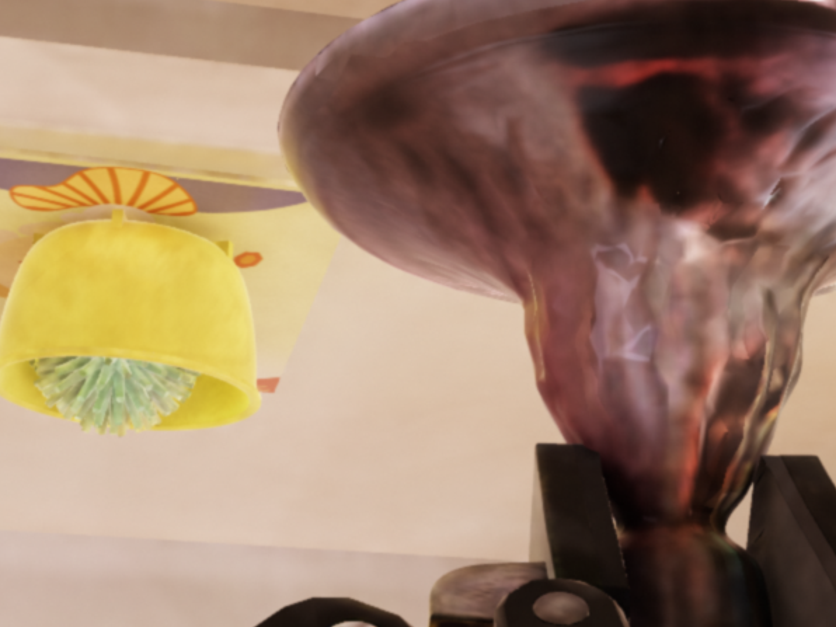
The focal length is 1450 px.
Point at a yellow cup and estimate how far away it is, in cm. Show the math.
Location: (63, 310)
Endpoints: (5, 302), (255, 335)
Size in the image = √((255 - 5)² + (335 - 302)²) = 252 px
True size ≈ 5.4 cm
Depth = focal length · true size / size in the image = 1450 · 5.4 / 252 = 31.1 cm
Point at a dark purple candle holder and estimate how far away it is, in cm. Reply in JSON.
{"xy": [671, 82], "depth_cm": 14.8}
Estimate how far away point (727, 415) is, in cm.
16.3
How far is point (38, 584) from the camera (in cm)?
64.0
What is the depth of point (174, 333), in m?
0.30
